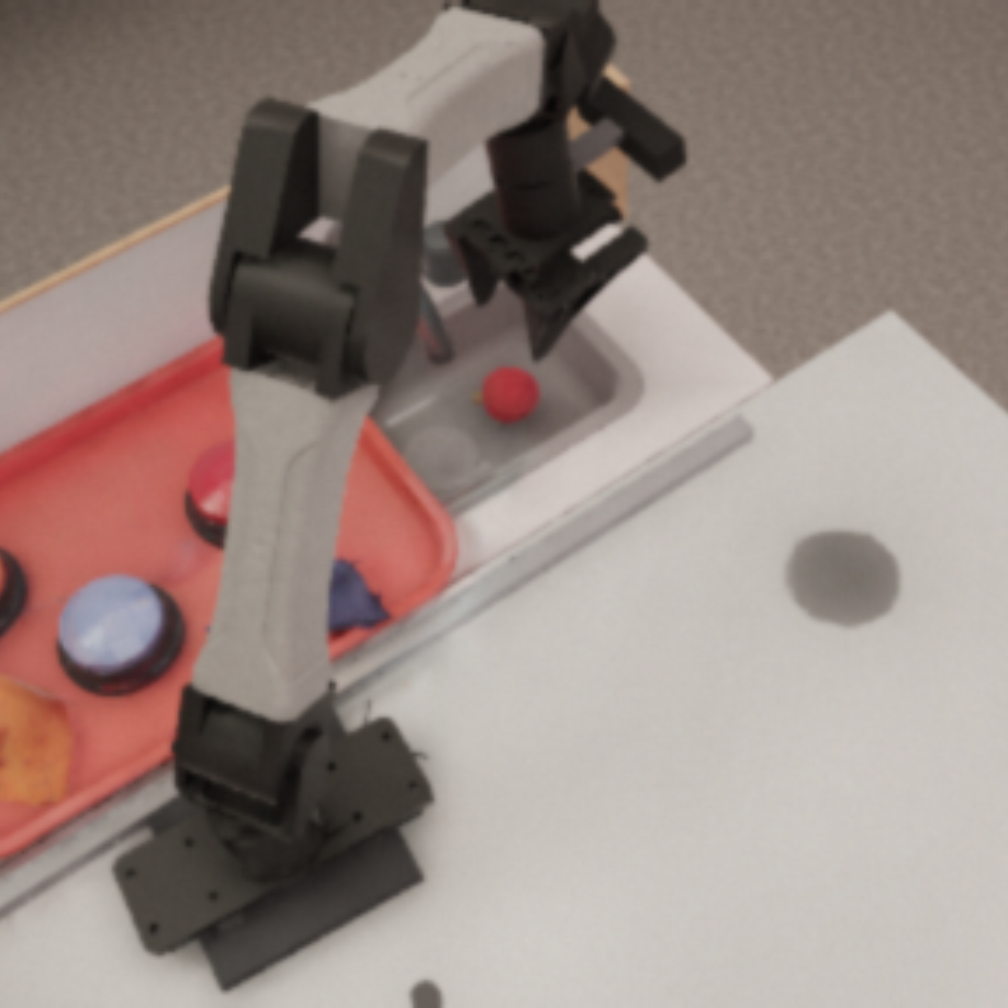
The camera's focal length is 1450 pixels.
Width across the pale blue button located at 124,631, please.
I'd say 3.5 inches.

Need the farther of the pale blue button located at 124,631 and the round red toy from the camera.
The round red toy lies farther out.

Can you estimate how far the pale blue button located at 124,631 is from the round red toy located at 523,393?
Around 14.4 inches.

